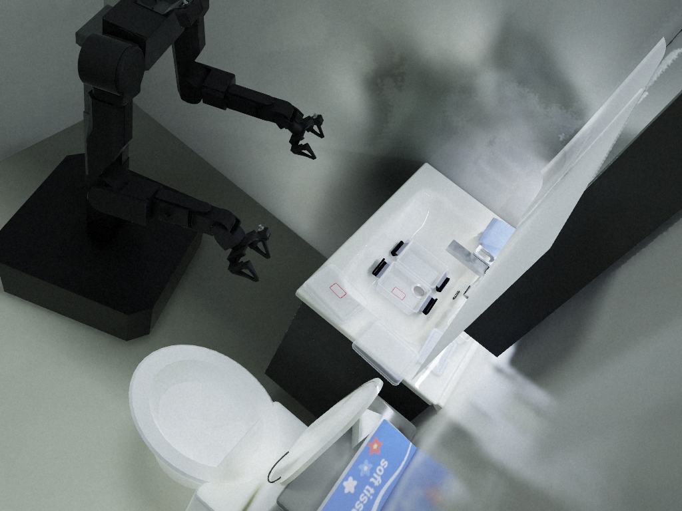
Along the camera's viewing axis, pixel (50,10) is 2.2 m out.
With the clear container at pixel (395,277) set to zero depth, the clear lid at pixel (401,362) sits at -0.4 m.
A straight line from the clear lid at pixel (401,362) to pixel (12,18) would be 1.8 m long.
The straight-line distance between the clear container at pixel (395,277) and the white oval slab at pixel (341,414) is 0.6 m.
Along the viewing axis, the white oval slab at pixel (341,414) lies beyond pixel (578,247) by 0.4 m.
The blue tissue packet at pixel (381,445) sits 1.5 m from the camera.
